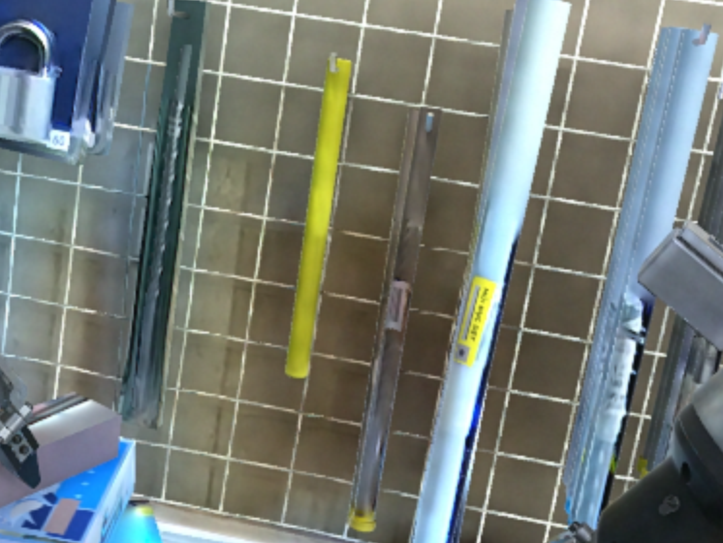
Let me know the depth of point <532, 101>. Use m. Roughly is fine. Return JSON.
=> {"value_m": 0.62}
How far back from the lens is the blue box @ <53, 524>? Use m. Roughly is fine. Return JSON.
=> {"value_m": 0.65}
Which is nearer to the camera, would you say: the tube @ <535, 39> or the long dark strip @ <181, 97>? Return JSON.
=> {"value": "tube"}
How far away from the viewer does the padlock @ <47, 28> sit? Use m. Roughly is fine. Return JSON.
=> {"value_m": 0.73}
Tell me how far into the scene point <398, 266> sits, measured from the camera. Use m. Roughly is fine. Return JSON.
=> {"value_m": 0.81}
Compute the depth of point <61, 68> in camera coordinates. Use m. Roughly is fine. Return JSON.
=> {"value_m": 0.74}
please estimate depth for point <692, 338>
Use m. Roughly is fine. Return JSON.
=> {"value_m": 0.73}
Estimate depth: point <175, 210>. Use m. Roughly is fine. Return JSON.
=> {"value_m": 0.84}
